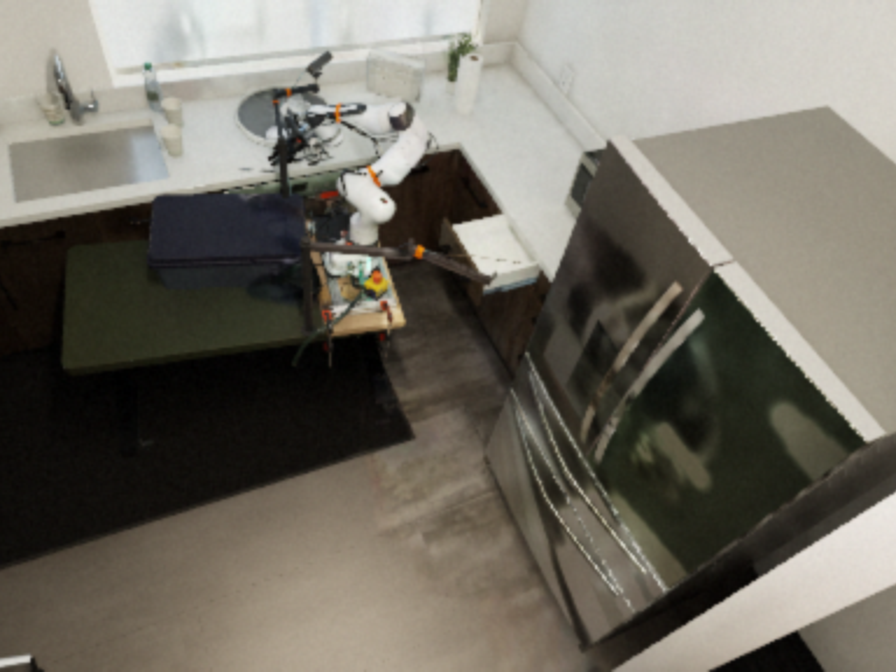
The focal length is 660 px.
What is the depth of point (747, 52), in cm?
229.2
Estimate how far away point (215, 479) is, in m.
2.84
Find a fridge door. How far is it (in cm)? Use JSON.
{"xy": [654, 271], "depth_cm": 160.4}
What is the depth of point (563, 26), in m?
3.18
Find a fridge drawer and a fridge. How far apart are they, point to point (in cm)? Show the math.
Fridge drawer: pixel (607, 530), depth ≈ 207.5 cm
Fridge: pixel (782, 180), depth ≈ 168.9 cm
Gap across the image ≈ 107.2 cm
Depth gap = 207.5 - 168.9 = 38.6 cm
Straight-line distance = √(gap across the image² + depth gap²) = √(107.2² + 38.6²) = 113.9 cm
